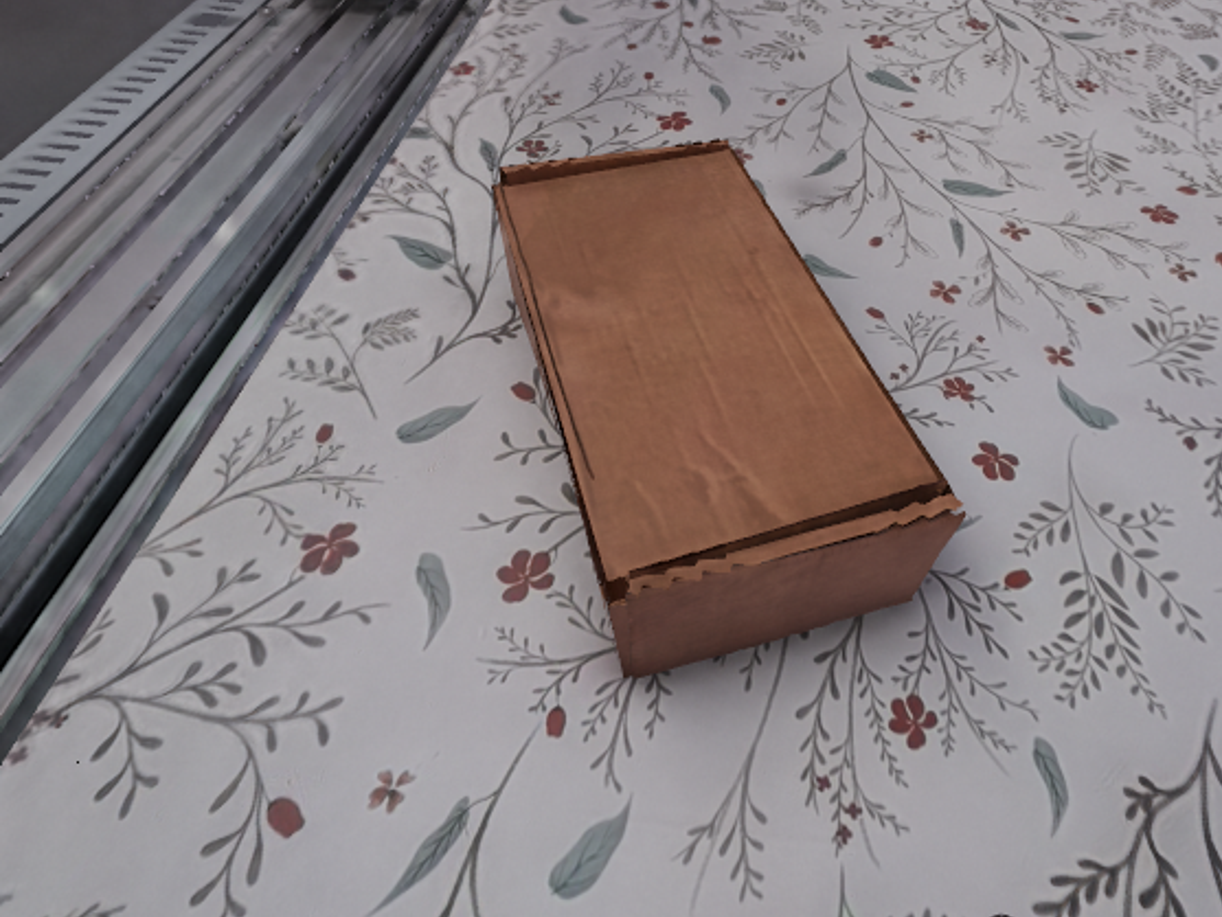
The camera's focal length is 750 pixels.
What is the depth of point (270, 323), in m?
0.324
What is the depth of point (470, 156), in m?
0.371
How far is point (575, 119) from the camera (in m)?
0.396
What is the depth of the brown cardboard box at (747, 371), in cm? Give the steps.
Physical size ≈ 9.3 cm
Opposite edges: (559, 426), (855, 341)
Size in pixels = √((855 − 559)² + (426 − 341)²) = 308 px
Depth = focal length × physical size / size in pixels = 750 × 9.3 / 308 = 22.6 cm
